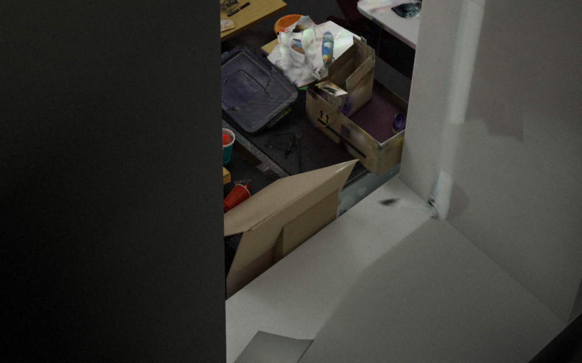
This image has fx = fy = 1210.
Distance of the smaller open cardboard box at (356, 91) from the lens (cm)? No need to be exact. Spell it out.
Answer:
Four hundred forty centimetres
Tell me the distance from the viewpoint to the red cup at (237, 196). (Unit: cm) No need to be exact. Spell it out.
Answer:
Four hundred thirty-six centimetres
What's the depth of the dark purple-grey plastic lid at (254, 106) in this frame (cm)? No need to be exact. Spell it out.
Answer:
Four hundred sixty-one centimetres
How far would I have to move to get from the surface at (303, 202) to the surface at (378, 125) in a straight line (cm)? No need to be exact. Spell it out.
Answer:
Fifty-three centimetres
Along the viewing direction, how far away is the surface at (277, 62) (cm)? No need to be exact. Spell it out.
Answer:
Four hundred sixty-eight centimetres
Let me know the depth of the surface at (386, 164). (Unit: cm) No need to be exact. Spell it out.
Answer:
Four hundred forty-one centimetres
